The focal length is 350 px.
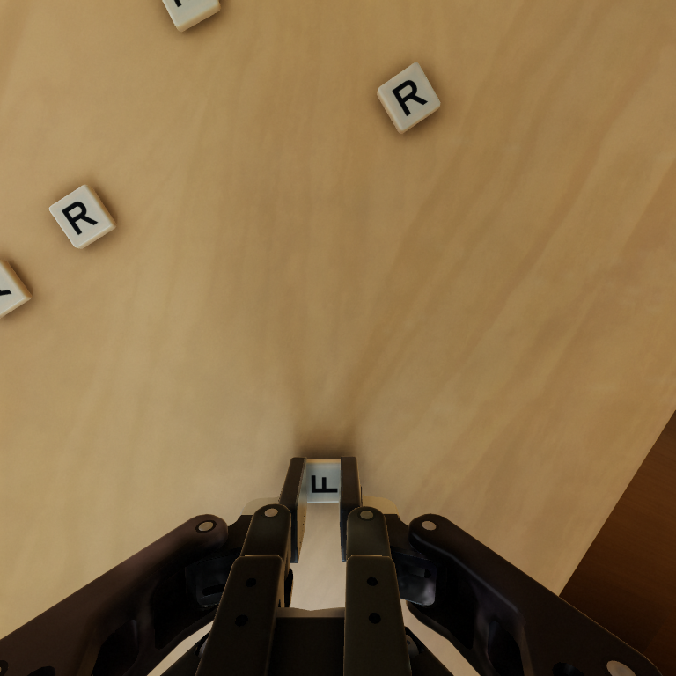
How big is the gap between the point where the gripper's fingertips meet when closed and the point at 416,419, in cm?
4.9

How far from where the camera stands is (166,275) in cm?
14.9

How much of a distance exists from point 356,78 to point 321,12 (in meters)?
0.03

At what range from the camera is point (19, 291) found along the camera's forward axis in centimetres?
14.4

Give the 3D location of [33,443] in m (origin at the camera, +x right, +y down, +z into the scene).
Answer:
(-0.136, 0.047, 0.158)

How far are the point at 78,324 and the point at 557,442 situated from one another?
0.22 metres

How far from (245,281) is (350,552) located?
10.7cm

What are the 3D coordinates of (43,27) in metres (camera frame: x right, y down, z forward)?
(-0.113, -0.119, 0.135)

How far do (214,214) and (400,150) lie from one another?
81 mm

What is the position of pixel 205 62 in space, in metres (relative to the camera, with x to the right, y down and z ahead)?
(-0.052, -0.108, 0.138)

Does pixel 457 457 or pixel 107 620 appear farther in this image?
pixel 457 457

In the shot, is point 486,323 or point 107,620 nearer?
point 107,620

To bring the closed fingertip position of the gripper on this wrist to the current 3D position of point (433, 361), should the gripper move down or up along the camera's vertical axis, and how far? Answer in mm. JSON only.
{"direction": "up", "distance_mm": 52}

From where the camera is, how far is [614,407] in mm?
161

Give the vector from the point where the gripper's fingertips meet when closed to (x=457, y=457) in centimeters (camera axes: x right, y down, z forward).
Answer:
(6.1, -0.7, 0.8)

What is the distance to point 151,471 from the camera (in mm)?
161

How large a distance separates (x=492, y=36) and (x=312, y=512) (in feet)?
0.70

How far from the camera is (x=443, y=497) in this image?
165 mm

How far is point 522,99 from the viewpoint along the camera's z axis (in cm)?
14.2

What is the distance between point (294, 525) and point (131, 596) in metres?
0.05

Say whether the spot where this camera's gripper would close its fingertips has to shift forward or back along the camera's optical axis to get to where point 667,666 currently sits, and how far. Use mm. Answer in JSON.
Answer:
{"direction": "forward", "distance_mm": 907}

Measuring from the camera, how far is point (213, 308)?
5.95 inches

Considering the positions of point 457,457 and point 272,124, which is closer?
point 272,124

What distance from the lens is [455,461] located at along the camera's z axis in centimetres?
16.3

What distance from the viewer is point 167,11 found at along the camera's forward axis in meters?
0.14
